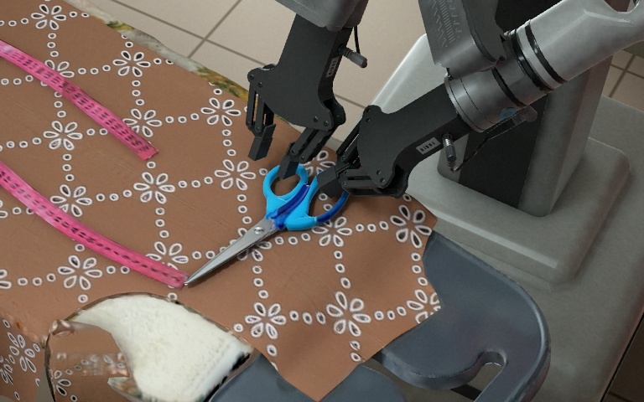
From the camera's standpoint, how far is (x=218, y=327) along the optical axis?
120.5 centimetres

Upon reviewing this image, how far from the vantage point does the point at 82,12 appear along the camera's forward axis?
1.457 metres

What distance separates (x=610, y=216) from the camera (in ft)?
6.966

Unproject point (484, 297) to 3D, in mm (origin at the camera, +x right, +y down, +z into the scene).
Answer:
(136, 81, 1263)

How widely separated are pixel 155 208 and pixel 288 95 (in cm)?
15.1

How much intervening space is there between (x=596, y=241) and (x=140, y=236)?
98.2 cm

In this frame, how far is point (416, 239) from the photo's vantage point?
129.2cm

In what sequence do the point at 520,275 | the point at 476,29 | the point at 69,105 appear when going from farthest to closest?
the point at 520,275 > the point at 69,105 > the point at 476,29

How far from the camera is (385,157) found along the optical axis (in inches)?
48.78

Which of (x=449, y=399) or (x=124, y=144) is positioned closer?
(x=124, y=144)

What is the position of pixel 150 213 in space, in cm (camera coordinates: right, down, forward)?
(-14.6, 1.1, 128.3)

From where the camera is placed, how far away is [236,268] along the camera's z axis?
1.245 m

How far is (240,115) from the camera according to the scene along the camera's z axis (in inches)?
53.88

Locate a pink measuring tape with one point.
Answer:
[52, 213]

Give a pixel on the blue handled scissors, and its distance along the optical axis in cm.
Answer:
[277, 206], 128.0 cm

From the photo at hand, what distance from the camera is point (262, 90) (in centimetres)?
127.0

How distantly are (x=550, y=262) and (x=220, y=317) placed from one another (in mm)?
896

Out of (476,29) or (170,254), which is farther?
(170,254)

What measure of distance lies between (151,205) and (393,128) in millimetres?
219
